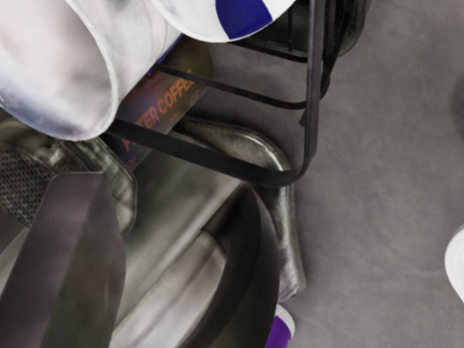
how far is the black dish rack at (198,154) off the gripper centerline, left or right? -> Left: 49 millimeters.
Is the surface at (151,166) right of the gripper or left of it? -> Left.
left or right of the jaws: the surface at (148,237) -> Left.
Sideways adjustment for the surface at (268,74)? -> Left: 23 millimeters.
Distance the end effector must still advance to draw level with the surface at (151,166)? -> 256 millimeters.
